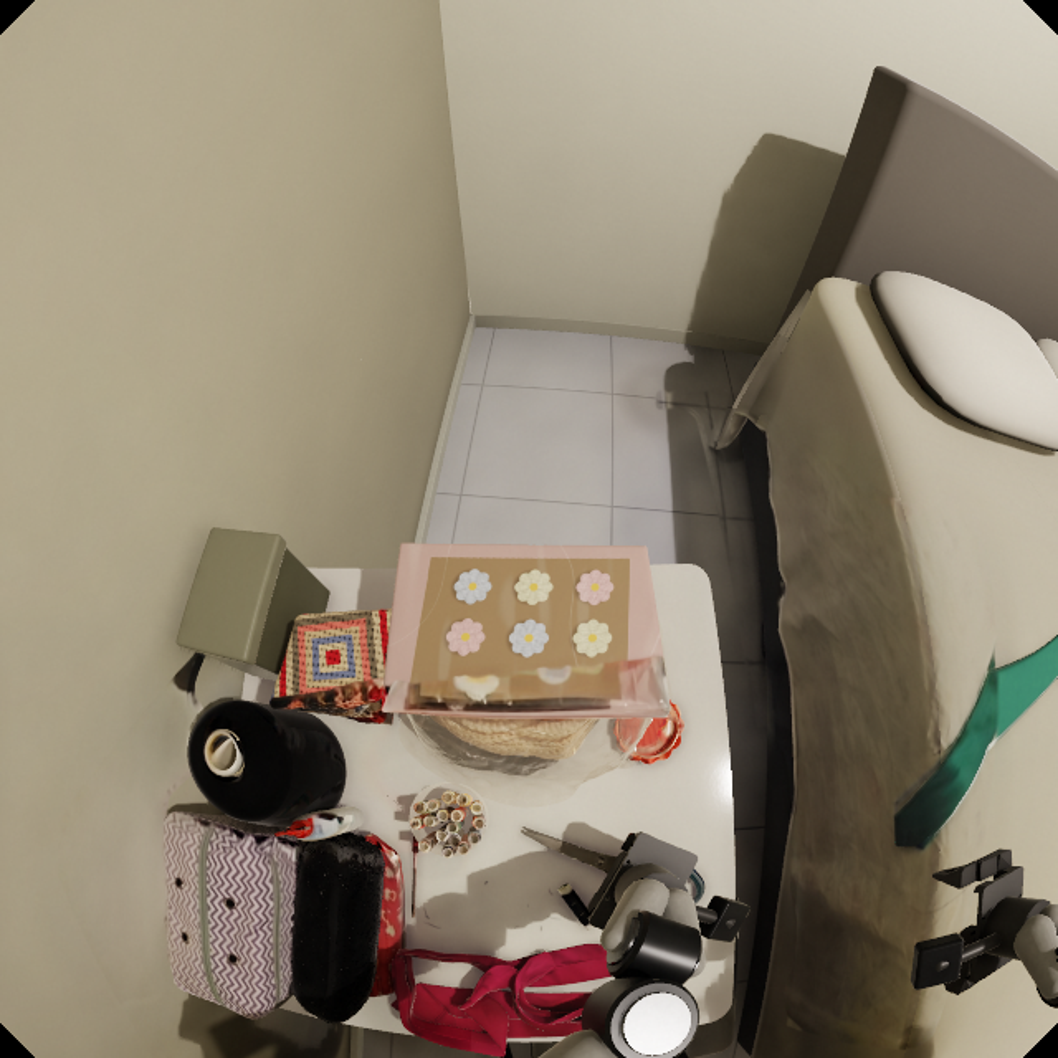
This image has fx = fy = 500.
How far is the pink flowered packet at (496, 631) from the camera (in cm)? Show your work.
Real size ≈ 25.4 cm
Opposite edges: (388, 631), (659, 631)
Apparent size = 659 − 388 = 271 px
Depth = focal length × real size ÷ apparent size = 500 × 25.4 ÷ 271 = 46.9 cm
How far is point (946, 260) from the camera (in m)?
0.800
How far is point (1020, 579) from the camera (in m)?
0.555
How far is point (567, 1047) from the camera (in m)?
0.184
